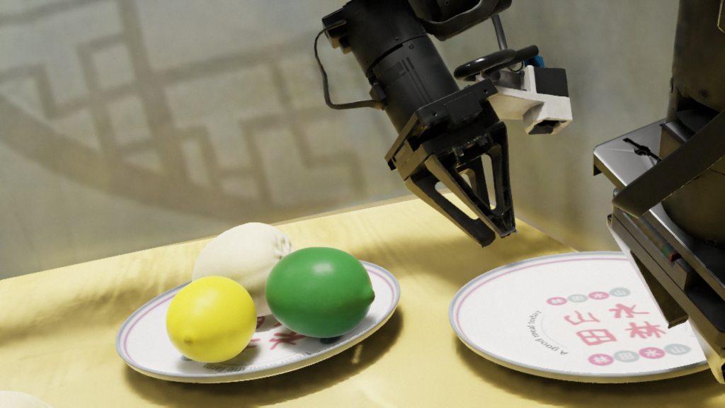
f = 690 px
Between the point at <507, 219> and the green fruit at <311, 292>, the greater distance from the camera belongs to the point at <507, 219>.
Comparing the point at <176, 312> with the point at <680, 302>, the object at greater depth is the point at <176, 312>.
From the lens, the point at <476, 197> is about 19.1 inches away.
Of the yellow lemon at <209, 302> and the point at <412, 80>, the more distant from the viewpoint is the point at <412, 80>.
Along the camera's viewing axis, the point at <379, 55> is 19.9 inches out.
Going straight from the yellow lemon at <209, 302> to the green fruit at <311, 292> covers 2.4 inches.
